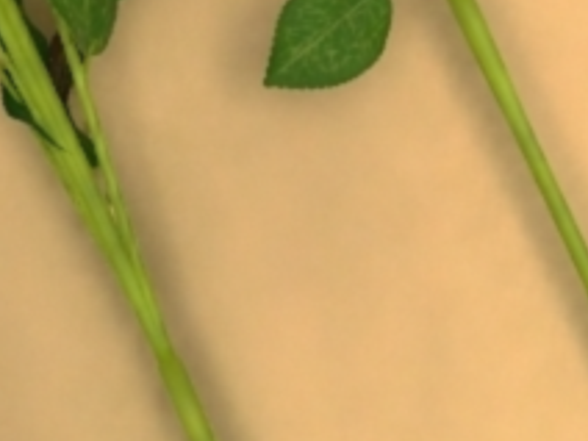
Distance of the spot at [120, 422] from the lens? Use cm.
28.6 centimetres from the camera.

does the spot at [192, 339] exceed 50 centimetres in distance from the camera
no

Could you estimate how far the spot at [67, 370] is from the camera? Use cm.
It's about 28.6 centimetres away.

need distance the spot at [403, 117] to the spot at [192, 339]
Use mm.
roughly 70 millimetres

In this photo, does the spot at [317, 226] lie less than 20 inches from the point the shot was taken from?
yes

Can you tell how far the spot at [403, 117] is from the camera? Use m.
0.296 metres or so.

